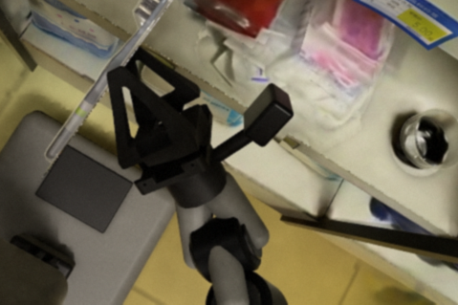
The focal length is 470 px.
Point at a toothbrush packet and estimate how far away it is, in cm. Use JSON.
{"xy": [151, 12], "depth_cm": 35.5}
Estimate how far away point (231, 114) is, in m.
1.116
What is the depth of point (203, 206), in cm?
43.7
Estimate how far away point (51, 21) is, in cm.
106.6
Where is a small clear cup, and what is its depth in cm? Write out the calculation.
Pixel: (456, 126)
Opposite edges: (433, 109), (433, 168)
Size in pixels = 168 − 109 = 59 px
Physical size ≈ 9.0 cm
Depth = focal length × physical size / size in pixels = 470 × 9.0 / 59 = 71.7 cm
